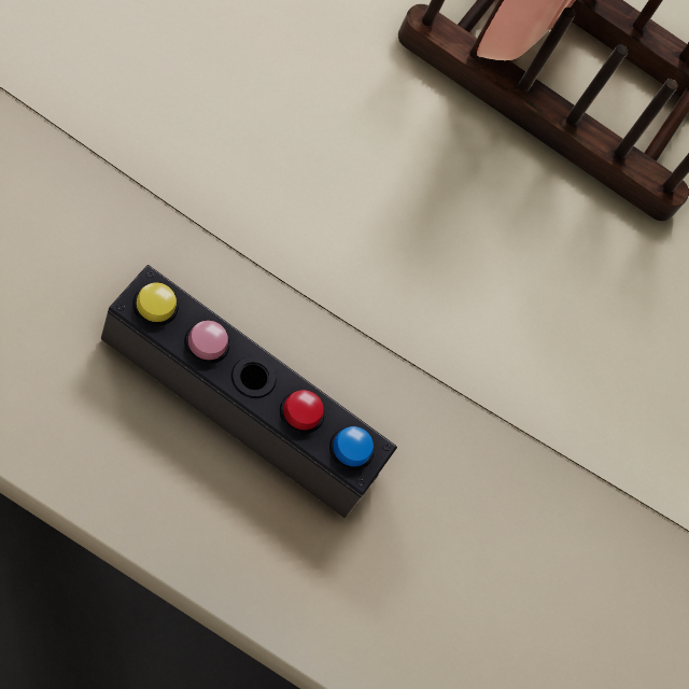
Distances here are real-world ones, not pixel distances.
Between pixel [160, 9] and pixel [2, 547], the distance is 79.4 centimetres.
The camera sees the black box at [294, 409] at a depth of 81.4 centimetres.
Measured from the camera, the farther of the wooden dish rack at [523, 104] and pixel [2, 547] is pixel [2, 547].
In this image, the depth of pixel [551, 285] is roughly 94.8 centimetres.
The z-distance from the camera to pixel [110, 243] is 88.4 centimetres.
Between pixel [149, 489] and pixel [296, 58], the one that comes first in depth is pixel [149, 489].
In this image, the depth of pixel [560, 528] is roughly 87.9 centimetres.
